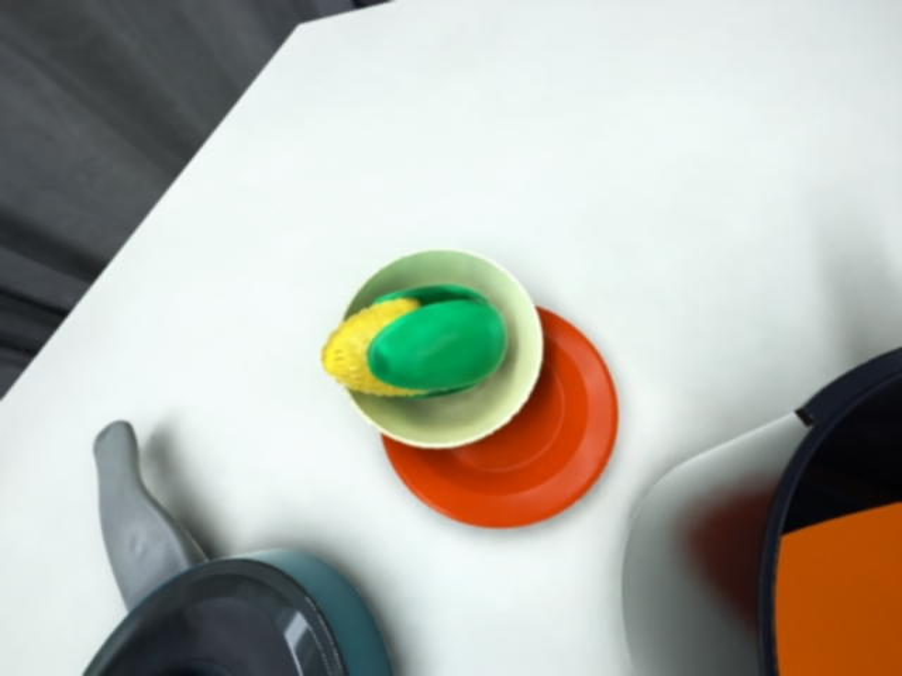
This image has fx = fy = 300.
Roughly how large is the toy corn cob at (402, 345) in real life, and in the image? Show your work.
True size ≈ 6.7 cm
Opposite edges: (321, 359), (505, 328)
Size in pixels = √((505 − 321)² + (359 − 328)²) = 187 px
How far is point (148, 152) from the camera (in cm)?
59.9
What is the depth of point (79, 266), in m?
0.558
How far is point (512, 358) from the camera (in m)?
0.137
